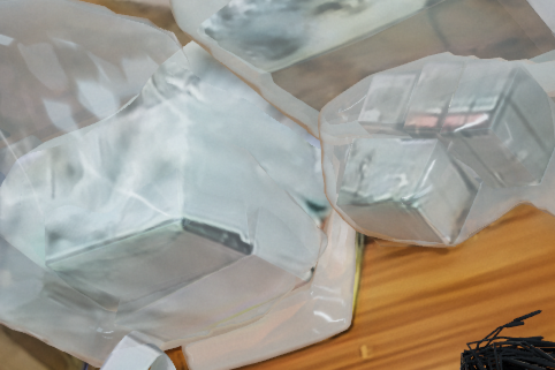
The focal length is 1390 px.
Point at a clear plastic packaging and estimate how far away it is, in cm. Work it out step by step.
Pixel: (539, 141)
Opposite edges: (460, 68), (488, 225)
Apparent size = √((488 − 460)² + (225 − 68)²) = 159 px
Physical size ≈ 8.6 cm
Depth = focal length × physical size ÷ apparent size = 1390 × 8.6 ÷ 159 = 75.2 cm
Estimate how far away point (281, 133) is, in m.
0.80
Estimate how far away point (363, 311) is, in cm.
77.9
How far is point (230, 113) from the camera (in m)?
0.77
